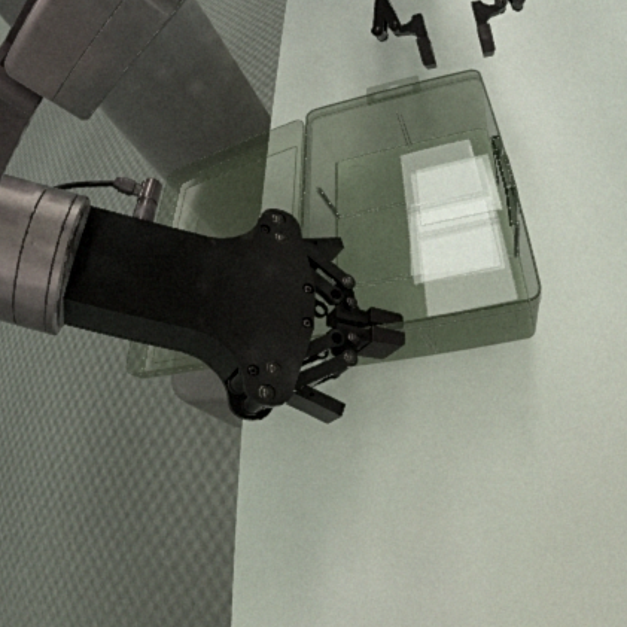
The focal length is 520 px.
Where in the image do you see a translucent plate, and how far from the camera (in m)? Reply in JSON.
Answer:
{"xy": [446, 186], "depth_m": 0.296}

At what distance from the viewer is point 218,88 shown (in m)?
0.539

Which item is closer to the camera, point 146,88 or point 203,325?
point 203,325

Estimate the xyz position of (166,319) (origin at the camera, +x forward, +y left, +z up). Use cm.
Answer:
(18.6, 5.4, -0.3)

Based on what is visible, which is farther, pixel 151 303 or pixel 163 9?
pixel 151 303

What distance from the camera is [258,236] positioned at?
219 millimetres

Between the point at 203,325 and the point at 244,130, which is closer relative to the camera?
the point at 203,325

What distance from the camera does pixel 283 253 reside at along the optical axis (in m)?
0.220

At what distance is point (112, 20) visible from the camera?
0.077m

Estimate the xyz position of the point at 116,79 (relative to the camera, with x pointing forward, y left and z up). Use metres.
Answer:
(0.089, 0.039, 0.045)

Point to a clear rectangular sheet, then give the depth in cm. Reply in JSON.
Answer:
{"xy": [465, 256], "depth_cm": 26.8}

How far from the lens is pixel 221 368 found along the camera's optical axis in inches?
8.13

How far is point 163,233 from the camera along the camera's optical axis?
0.656 ft

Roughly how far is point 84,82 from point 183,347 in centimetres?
13.1

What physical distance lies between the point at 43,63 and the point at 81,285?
0.345 ft

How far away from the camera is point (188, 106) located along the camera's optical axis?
52.6cm

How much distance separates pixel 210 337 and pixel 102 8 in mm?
132

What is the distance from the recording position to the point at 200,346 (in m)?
0.201

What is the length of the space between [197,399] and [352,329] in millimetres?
755
